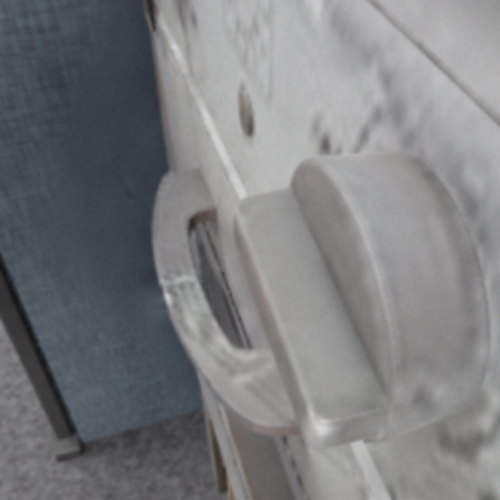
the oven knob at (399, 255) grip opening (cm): 3.0
